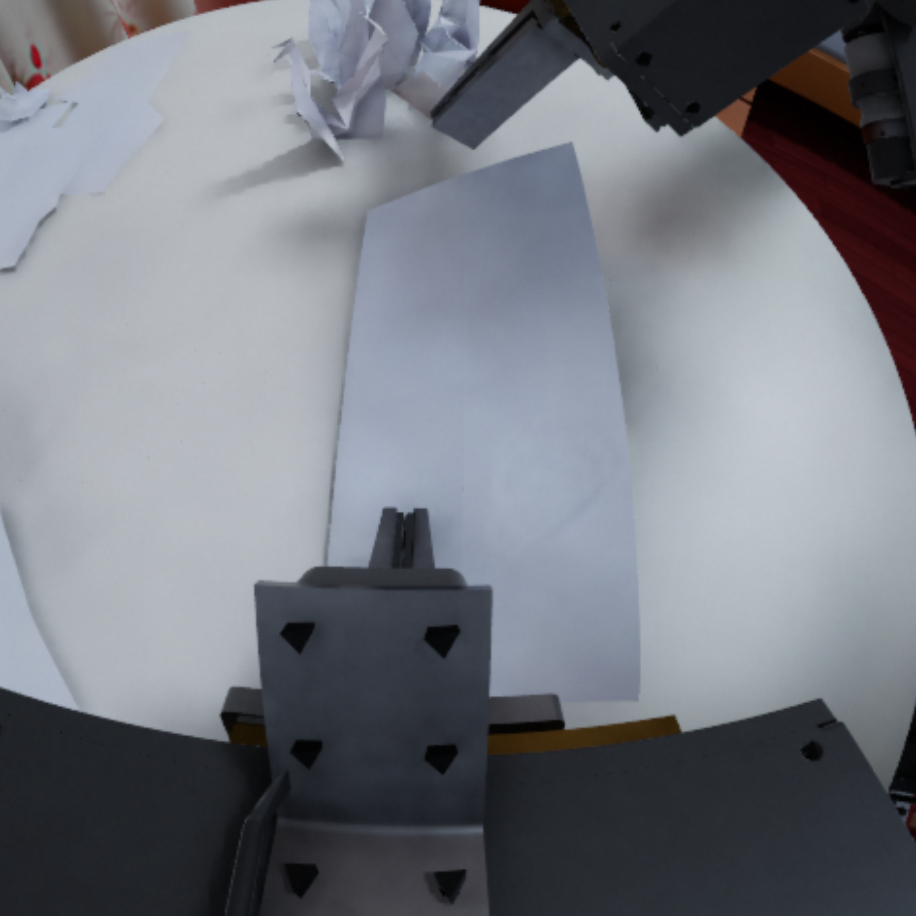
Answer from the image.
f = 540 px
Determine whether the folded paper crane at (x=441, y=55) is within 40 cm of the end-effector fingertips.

Yep.

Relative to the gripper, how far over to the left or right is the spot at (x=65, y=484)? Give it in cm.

left 15.3

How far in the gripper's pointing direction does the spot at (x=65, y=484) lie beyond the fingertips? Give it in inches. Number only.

1.6

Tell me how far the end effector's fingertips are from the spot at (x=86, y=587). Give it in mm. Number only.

138

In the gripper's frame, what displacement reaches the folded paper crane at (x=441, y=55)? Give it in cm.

right 1.5, up 19.3, forward 19.5

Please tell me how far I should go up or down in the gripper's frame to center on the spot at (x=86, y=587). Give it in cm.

down 3.8

